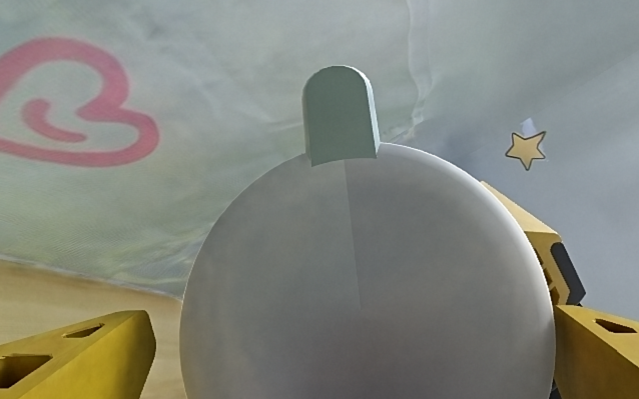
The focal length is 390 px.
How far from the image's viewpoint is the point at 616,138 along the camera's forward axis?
57.4 cm

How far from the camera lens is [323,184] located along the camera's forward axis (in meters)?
0.10

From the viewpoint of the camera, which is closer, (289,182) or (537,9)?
(289,182)

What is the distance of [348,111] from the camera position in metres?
0.10

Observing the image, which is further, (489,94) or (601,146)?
(601,146)

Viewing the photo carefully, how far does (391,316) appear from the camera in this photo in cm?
8.9

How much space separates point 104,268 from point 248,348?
479 mm

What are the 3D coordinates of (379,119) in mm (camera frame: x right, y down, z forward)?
(72, -97, 437)

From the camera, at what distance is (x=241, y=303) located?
9.3cm

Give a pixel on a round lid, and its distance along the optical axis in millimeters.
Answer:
(430, 331), 87 millimeters

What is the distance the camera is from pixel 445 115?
51.5 centimetres

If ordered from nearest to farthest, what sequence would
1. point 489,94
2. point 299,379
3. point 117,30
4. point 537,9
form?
1. point 299,379
2. point 117,30
3. point 537,9
4. point 489,94

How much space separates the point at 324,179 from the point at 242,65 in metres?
0.23

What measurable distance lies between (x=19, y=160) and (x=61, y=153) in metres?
0.03

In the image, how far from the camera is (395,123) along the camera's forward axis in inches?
18.94

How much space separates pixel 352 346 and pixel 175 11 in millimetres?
240

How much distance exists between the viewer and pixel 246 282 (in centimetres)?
9.4

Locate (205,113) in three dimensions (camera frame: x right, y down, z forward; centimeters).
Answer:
(-9.1, -7.4, 32.1)
